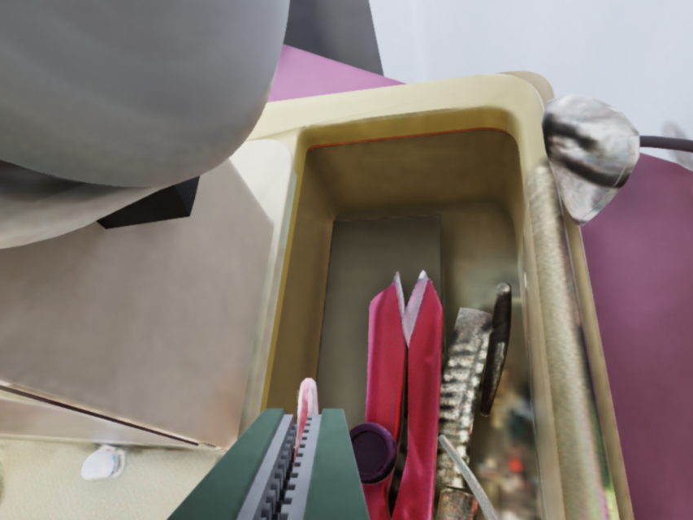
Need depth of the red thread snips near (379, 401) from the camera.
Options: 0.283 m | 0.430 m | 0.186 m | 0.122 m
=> 0.186 m
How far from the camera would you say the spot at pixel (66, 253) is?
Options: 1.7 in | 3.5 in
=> 3.5 in
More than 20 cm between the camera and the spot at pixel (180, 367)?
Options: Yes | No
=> No
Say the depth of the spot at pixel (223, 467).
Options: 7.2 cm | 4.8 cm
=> 7.2 cm
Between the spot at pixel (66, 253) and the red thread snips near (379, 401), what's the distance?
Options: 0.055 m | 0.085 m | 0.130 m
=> 0.130 m
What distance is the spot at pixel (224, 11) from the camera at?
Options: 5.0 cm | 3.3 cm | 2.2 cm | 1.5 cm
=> 5.0 cm
